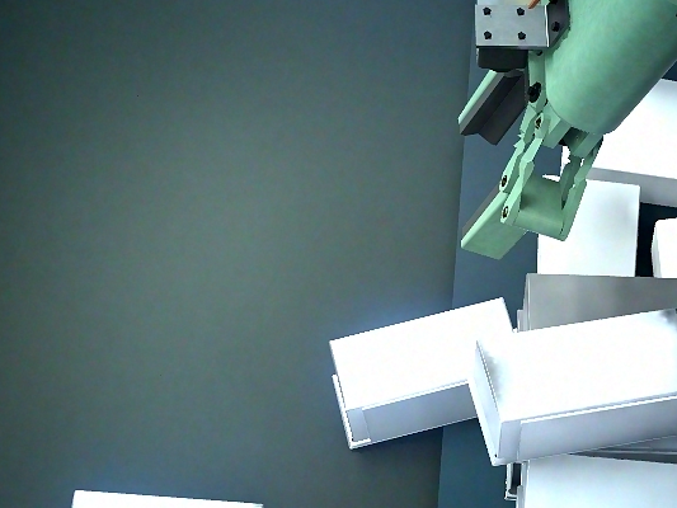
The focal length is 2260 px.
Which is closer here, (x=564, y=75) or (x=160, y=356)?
(x=564, y=75)

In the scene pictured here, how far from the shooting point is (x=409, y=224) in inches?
53.37

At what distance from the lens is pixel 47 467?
1.240 metres

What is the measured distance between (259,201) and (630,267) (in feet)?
0.760

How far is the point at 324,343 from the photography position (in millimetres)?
1296

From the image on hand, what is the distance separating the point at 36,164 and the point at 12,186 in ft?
0.073

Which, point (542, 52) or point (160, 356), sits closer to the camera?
point (542, 52)

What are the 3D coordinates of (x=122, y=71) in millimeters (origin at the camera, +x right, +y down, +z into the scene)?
(-137, -116, 1438)

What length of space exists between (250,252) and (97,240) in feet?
0.301

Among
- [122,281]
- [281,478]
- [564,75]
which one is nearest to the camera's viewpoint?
[564,75]

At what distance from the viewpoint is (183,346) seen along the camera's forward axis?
1.295 m

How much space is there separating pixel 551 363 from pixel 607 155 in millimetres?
296

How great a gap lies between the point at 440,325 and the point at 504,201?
0.545ft

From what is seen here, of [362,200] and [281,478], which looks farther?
[362,200]

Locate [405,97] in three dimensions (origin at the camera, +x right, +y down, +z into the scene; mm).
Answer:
(42, -99, 1424)

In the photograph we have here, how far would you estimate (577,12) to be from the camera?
1.054 m

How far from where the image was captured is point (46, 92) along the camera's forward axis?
56.13 inches

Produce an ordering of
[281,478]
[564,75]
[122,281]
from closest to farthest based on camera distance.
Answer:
1. [564,75]
2. [281,478]
3. [122,281]

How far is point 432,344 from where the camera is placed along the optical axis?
4.080ft

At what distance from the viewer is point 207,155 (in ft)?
4.564

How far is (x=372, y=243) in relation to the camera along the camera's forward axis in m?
1.346

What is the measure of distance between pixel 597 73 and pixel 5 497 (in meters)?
0.415

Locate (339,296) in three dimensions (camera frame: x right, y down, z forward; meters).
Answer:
(0.001, 0.025, 1.319)
